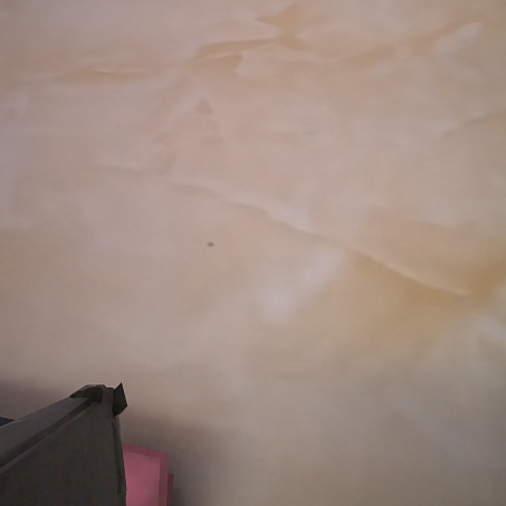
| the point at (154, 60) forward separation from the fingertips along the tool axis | 16 cm. |
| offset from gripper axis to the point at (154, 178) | Left: 3 cm and down: 1 cm. |
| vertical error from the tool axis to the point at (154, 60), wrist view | Up: 1 cm. |
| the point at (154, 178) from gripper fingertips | 13 cm. |
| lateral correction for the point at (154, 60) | Left. |
